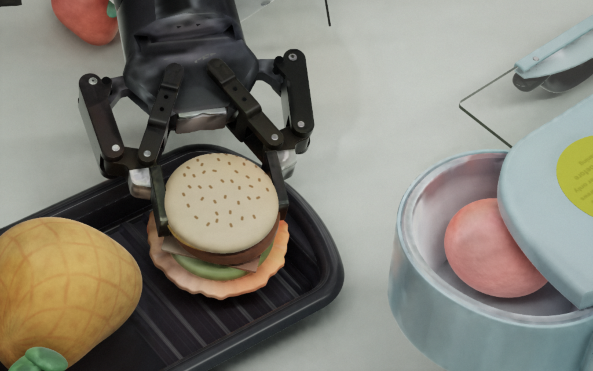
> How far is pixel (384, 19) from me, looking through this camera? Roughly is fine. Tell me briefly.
About 128 centimeters from the camera.
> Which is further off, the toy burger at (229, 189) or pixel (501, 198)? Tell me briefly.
It would be the toy burger at (229, 189).
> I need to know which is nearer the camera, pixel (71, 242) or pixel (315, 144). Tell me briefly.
It's pixel (71, 242).
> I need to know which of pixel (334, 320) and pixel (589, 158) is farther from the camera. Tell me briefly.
Pixel (334, 320), it's more distant.
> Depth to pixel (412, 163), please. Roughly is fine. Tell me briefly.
It's 118 centimeters away.
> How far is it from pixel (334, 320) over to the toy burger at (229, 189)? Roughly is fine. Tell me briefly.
Around 11 centimeters.
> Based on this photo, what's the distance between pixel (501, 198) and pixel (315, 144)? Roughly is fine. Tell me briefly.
Straight line: 32 centimeters.
